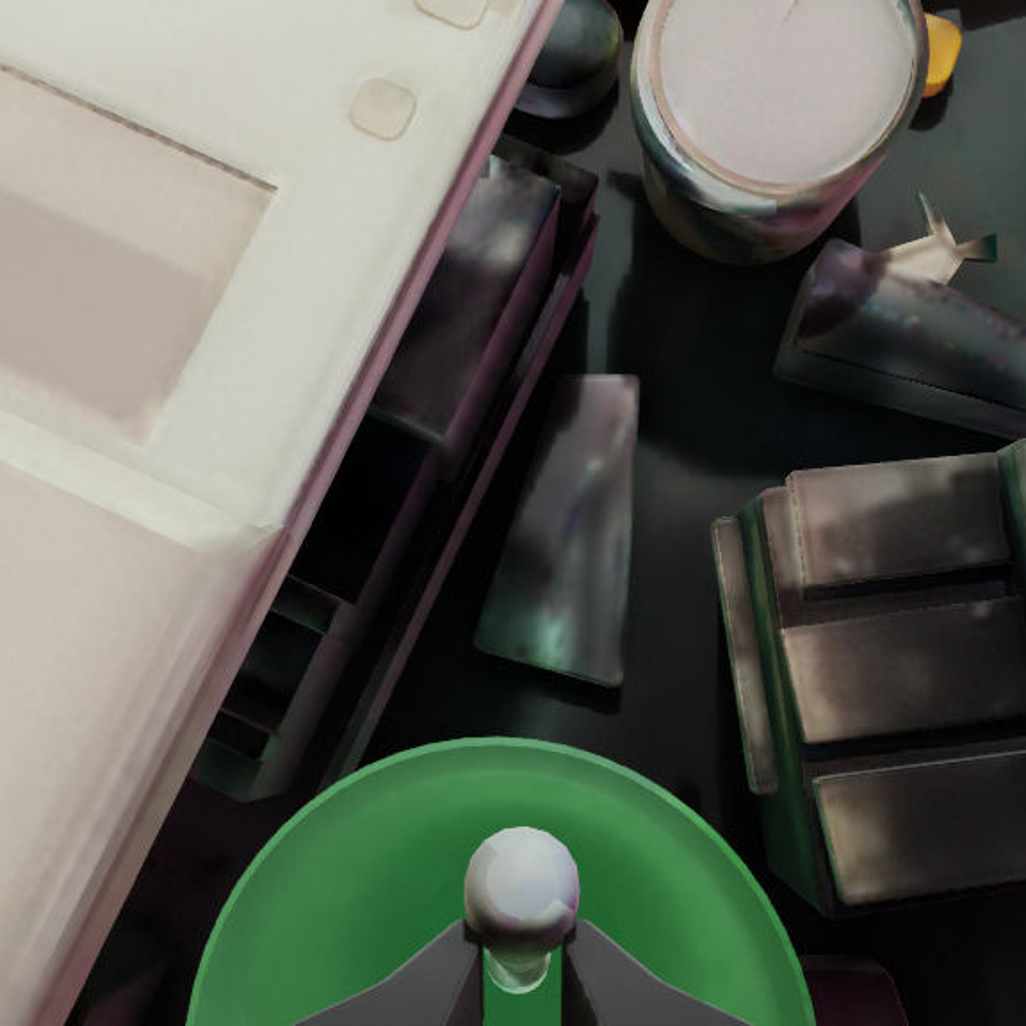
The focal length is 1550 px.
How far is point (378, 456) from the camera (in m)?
0.292
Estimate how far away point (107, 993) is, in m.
0.264
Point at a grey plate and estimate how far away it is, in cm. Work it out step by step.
Location: (565, 578)
Edge pixels: (548, 669), (565, 374)
Apparent size = sqrt((565 - 548)^2 + (669 - 374)^2) = 295 px
True size ≈ 6.4 cm
Depth = focal length * true size / apparent size = 1550 * 6.4 / 295 = 33.6 cm
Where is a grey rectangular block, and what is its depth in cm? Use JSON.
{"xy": [895, 339], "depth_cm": 31.1}
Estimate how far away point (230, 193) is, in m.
0.201
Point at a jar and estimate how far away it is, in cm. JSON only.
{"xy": [690, 221], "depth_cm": 32.6}
